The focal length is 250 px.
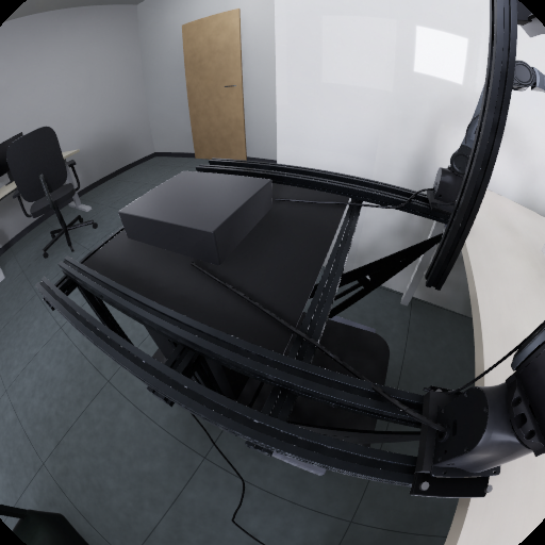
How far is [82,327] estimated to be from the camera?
29.5 cm

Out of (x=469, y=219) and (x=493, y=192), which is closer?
(x=469, y=219)

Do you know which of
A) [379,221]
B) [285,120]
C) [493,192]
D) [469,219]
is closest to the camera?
[469,219]

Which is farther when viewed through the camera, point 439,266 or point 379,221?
point 379,221

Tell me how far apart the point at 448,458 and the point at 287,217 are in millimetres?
504

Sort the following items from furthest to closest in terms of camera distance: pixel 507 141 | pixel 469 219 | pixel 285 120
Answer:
pixel 285 120, pixel 507 141, pixel 469 219

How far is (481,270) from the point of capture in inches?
15.80

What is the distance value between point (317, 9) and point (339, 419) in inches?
62.35

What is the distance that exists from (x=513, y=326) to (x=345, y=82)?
1054 millimetres

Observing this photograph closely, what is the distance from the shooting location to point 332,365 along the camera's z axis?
33.71 inches

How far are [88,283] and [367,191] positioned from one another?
0.66m

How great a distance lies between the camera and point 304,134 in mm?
1082

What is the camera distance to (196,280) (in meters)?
0.40

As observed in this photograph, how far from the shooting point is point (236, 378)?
2.156ft

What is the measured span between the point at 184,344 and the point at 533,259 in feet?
2.81

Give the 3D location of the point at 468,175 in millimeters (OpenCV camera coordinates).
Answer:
(276, -137, 262)

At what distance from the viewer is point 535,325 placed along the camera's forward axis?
28.7 cm

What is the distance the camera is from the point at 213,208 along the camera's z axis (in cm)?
43.8

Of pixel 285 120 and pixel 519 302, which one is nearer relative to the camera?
pixel 519 302

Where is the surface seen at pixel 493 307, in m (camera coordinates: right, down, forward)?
(0.398, 0.062, 0.331)

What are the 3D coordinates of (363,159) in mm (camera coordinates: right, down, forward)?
(415, -517, 1025)

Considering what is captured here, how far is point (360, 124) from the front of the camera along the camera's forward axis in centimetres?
92.6

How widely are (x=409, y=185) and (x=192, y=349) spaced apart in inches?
43.79
